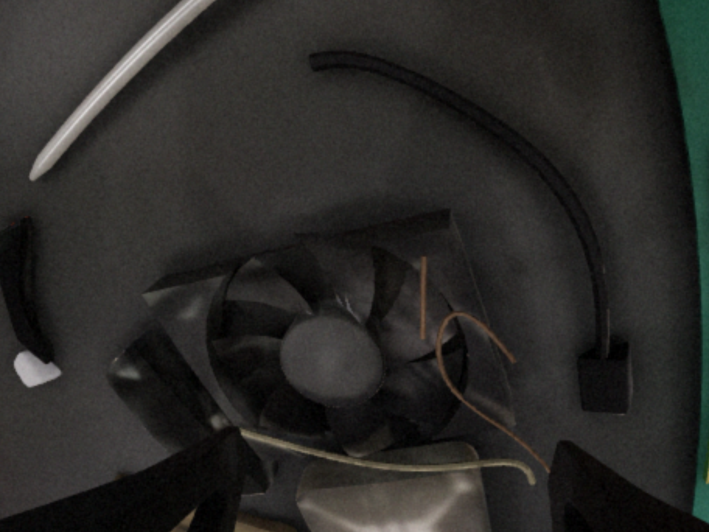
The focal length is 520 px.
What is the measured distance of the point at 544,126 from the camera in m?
0.14

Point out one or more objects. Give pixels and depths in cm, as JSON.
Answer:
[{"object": "black clip", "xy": [14, 262], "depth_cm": 17.5}, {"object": "black cable", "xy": [596, 380], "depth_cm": 16.0}, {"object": "black cooling fan", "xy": [266, 347], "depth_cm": 16.8}]

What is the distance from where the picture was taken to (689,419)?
0.555 ft

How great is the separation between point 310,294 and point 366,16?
0.09 m

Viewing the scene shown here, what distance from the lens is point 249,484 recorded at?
0.19 metres

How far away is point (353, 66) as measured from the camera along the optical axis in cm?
13.8

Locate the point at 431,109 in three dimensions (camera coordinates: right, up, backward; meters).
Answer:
(0.022, 0.046, -0.145)

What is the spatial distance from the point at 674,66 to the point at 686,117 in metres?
0.02

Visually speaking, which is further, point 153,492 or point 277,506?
point 277,506

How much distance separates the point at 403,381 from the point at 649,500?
0.327 feet

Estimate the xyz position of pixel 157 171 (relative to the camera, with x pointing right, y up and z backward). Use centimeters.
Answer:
(-6.6, 3.1, -16.3)

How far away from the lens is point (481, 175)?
150mm

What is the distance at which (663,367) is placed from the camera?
163 mm

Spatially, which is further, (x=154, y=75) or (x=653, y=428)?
(x=653, y=428)

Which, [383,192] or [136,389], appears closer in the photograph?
[383,192]

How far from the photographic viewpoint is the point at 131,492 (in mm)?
74

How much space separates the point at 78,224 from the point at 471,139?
0.467 ft

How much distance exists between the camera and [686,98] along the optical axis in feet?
0.40
